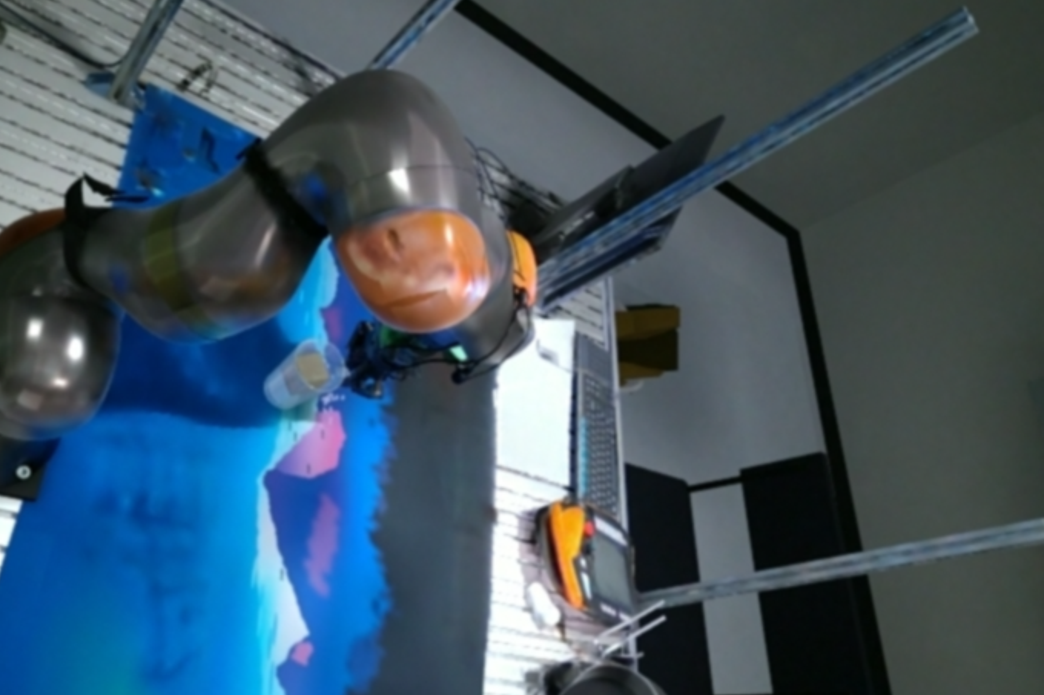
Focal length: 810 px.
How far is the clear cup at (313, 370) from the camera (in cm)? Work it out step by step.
True size: about 14.0 cm
Edges: (277, 406), (336, 348)
Size in pixels = sqrt((336 - 277)^2 + (406 - 348)^2) = 83 px
Depth = focal length * true size / size in pixels = 810 * 14.0 / 83 = 136.6 cm
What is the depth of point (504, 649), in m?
1.48
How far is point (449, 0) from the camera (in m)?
1.38
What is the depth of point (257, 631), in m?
1.20
